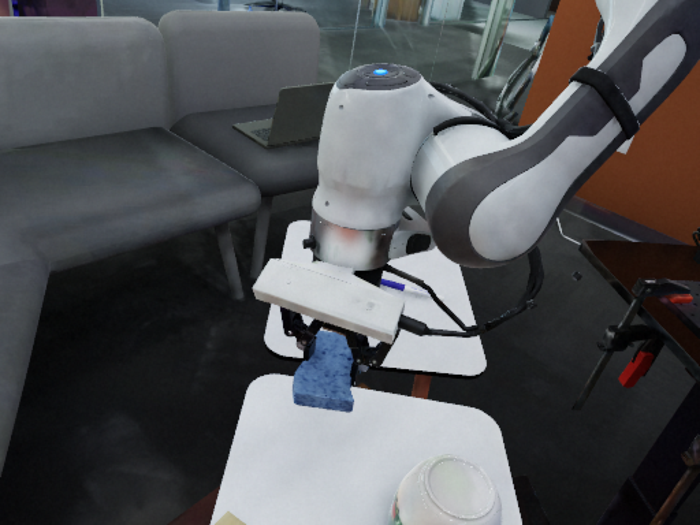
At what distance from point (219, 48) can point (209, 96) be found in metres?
0.176

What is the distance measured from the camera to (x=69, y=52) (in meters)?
1.611

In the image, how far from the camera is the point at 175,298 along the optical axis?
1869mm

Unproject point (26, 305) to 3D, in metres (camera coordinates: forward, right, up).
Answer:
(1.098, -0.644, -0.086)

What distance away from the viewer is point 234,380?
5.266ft

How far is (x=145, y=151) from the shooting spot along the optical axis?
173.3cm

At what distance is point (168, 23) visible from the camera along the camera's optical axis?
1893mm

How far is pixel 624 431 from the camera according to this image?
1683 millimetres

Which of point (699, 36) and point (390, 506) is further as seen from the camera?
point (390, 506)

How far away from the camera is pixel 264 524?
60.3cm

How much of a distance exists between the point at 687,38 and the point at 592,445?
1.483 m

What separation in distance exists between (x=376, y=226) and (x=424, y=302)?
51.7 centimetres

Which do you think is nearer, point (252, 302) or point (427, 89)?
point (427, 89)

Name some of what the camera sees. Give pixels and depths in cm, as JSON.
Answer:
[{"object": "laptop", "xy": [289, 120], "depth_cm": 185.8}]

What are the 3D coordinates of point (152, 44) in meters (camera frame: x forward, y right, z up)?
(1.780, -0.638, 0.705)

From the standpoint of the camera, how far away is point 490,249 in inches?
16.85

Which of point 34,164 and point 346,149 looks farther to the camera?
point 34,164

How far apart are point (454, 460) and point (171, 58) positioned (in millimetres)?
1782
